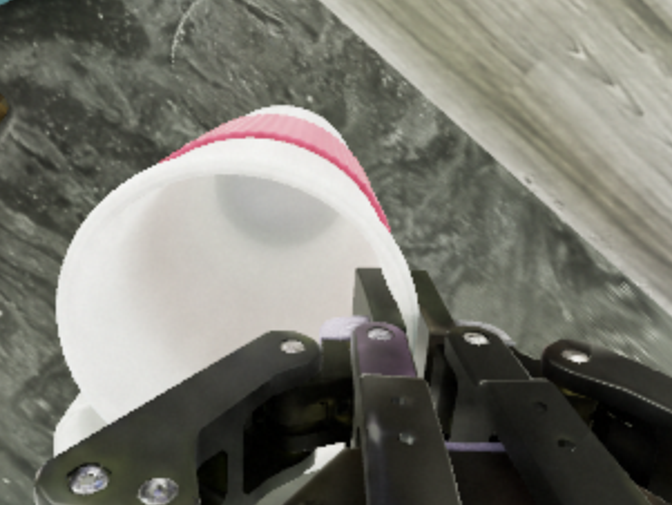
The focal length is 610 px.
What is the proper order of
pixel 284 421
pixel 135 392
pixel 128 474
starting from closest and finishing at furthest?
pixel 128 474
pixel 284 421
pixel 135 392

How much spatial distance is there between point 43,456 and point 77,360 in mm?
401

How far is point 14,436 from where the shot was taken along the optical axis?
481 millimetres

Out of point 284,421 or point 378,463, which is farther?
point 284,421

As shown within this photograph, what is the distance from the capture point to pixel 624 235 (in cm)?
134.9

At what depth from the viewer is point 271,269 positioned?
0.893 ft

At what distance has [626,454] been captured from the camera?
0.417 feet

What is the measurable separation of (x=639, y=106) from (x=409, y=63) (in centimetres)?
46.0

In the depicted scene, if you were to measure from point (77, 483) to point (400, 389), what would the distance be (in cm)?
5.1

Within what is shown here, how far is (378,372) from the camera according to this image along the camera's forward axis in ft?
0.376

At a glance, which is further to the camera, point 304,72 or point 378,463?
point 304,72

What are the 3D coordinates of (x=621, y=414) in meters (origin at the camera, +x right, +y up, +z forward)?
(0.055, -0.031, 0.126)

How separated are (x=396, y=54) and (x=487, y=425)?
118.1cm

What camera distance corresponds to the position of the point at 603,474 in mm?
88

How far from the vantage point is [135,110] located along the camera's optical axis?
0.394 m

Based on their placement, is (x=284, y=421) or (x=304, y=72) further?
(x=304, y=72)

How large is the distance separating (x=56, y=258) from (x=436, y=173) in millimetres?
274

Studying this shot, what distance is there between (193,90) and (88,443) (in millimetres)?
334

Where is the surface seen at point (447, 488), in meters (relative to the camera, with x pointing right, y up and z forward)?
(0.014, -0.031, 0.083)

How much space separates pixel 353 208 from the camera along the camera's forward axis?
0.454 ft

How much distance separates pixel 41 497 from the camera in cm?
8.1

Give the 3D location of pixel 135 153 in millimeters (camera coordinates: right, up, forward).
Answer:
(-137, 68, 404)

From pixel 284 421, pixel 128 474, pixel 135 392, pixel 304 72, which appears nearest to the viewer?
pixel 128 474
